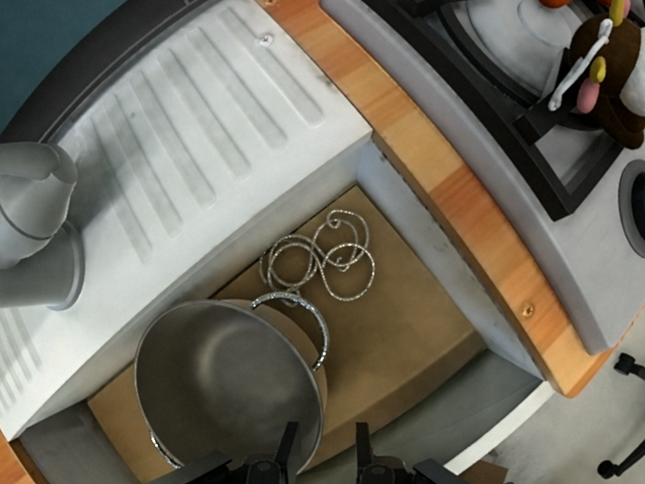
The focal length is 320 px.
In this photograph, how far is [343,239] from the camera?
0.216 metres

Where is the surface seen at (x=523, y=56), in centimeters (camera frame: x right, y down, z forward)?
(8.4, -7.8, 10.1)

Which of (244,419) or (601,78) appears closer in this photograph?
(601,78)

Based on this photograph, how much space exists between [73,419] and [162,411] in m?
0.139

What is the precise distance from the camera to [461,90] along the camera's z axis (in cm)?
10.3

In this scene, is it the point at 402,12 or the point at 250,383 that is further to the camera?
the point at 250,383

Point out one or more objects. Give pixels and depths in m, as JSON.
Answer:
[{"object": "brown white toy", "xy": [601, 56], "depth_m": 0.058}, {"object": "gray faucet lever", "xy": [32, 194], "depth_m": 0.072}]

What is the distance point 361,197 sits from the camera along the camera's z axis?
218 mm

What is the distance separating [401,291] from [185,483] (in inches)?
6.59

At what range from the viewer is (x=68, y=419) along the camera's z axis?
200 millimetres

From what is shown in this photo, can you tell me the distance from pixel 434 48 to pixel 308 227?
0.474 ft

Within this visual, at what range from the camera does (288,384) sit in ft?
0.692

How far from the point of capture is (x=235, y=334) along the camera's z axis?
219 millimetres

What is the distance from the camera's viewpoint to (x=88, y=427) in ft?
0.704

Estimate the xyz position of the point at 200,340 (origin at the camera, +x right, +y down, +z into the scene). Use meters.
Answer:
(-0.089, 0.071, 0.217)

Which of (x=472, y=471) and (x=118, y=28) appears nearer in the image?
(x=118, y=28)

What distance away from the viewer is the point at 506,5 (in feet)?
0.334

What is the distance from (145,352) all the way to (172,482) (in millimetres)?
106
